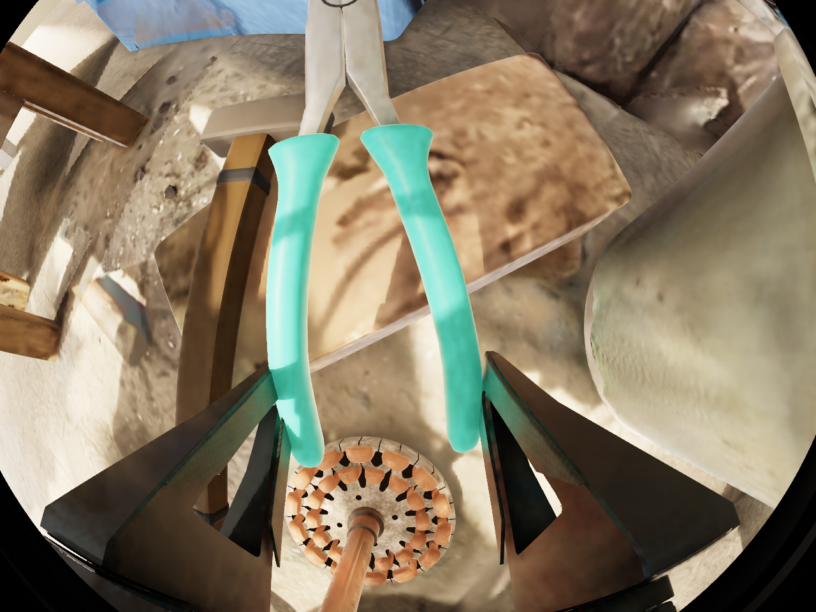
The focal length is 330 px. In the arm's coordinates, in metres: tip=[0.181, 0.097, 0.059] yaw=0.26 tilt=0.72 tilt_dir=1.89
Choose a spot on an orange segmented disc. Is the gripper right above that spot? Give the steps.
Orange segmented disc: pixel (370, 500)
Spot straight below the gripper: (401, 359)
Gap right in the picture ≈ -0.025 m
Gap up in the picture ≈ -0.098 m
Picture right, in the arm's axes = (cos(yaw), sin(yaw)) = (cos(0.26), sin(0.26)) = (0.966, 0.257)
Picture up, in the arm's axes = (-sin(yaw), cos(yaw)) = (-0.257, 0.966)
Move = gap right × picture right + gap up × picture up = -0.025 × (0.966, 0.257) + (-0.098) × (-0.257, 0.966) = (0.001, -0.101) m
Target = tip + move = (0.181, 0.097) + (0.001, -0.101) = (0.182, -0.004) m
Length of the move = √(0.001² + (-0.101)²) = 0.101 m
Lined up (within 0.02 m)? 0.101 ≥ 0.02, so no
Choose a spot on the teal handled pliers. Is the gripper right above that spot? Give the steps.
Teal handled pliers: pixel (412, 143)
Spot straight below the gripper: (401, 359)
Gap right in the picture ≈ 0.014 m
Gap up in the picture ≈ 0.057 m
Picture right, in the arm's axes = (cos(yaw), sin(yaw)) = (cos(0.26), sin(0.26)) = (0.966, 0.257)
Picture up, in the arm's axes = (-sin(yaw), cos(yaw)) = (-0.257, 0.966)
Move = gap right × picture right + gap up × picture up = 0.014 × (0.966, 0.257) + 0.057 × (-0.257, 0.966) = (-0.001, 0.059) m
Target = tip + move = (0.181, 0.097) + (-0.001, 0.059) = (0.180, 0.156) m
Length of the move = √((-0.001)² + 0.059²) = 0.059 m
Lined up (within 0.02 m)? 0.059 ≥ 0.02, so no
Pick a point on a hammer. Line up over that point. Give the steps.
Hammer: pixel (252, 136)
Spot straight below the gripper: (401, 359)
Gap right in the picture ≈ -0.071 m
Gap up in the picture ≈ 0.121 m
Picture right, in the arm's axes = (cos(yaw), sin(yaw)) = (cos(0.26), sin(0.26)) = (0.966, 0.257)
Picture up, in the arm's axes = (-sin(yaw), cos(yaw)) = (-0.257, 0.966)
Move = gap right × picture right + gap up × picture up = -0.071 × (0.966, 0.257) + 0.121 × (-0.257, 0.966) = (-0.100, 0.099) m
Target = tip + move = (0.181, 0.097) + (-0.100, 0.099) = (0.081, 0.196) m
Length of the move = √((-0.100)² + 0.099²) = 0.141 m
Lined up before moving (within 0.02 m)? 0.141 ≥ 0.02, so no
